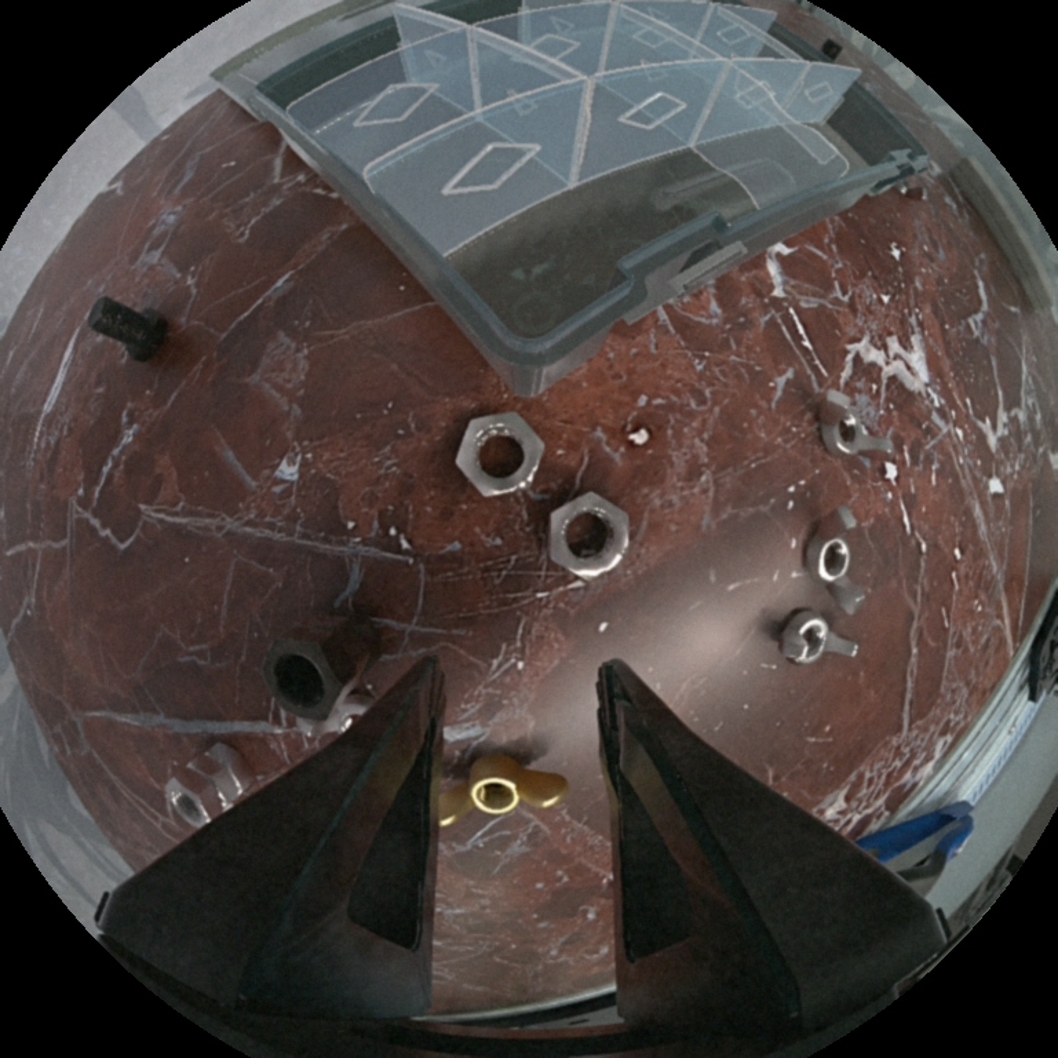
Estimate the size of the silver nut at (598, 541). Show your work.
Physical size ≈ 2.7 cm
Opposite edges: (549, 512), (626, 558)
Size in pixels = √((626 − 549)² + (558 − 512)²) = 90 px
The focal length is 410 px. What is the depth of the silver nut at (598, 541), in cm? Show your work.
Depth = focal length × physical size / size in pixels = 410 × 2.7 / 90 = 12.3 cm
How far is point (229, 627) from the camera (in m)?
0.131
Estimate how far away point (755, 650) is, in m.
0.136
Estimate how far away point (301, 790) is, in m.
0.037
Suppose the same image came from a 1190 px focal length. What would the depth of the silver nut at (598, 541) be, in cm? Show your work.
Depth = focal length × physical size / size in pixels = 1190 × 2.7 / 90 = 35.7 cm
